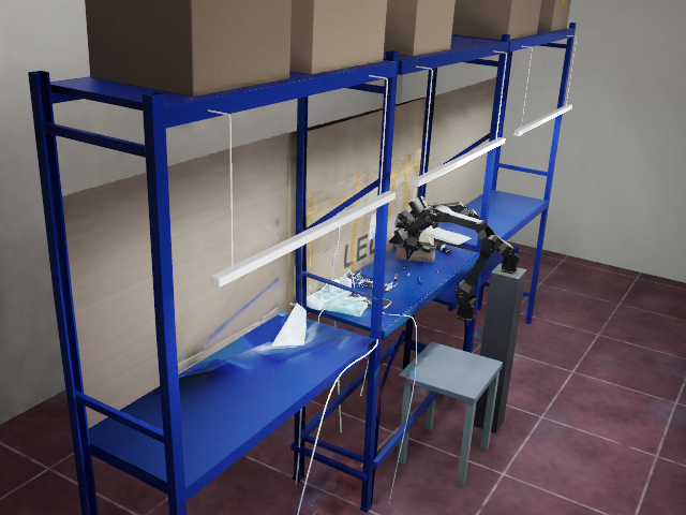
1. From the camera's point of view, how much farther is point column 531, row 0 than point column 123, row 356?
Approx. 137 cm.
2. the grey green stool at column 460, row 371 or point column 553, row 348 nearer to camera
The grey green stool at column 460, row 371.
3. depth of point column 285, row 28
Approx. 212 cm.
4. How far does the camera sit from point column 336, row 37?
Approx. 235 cm.
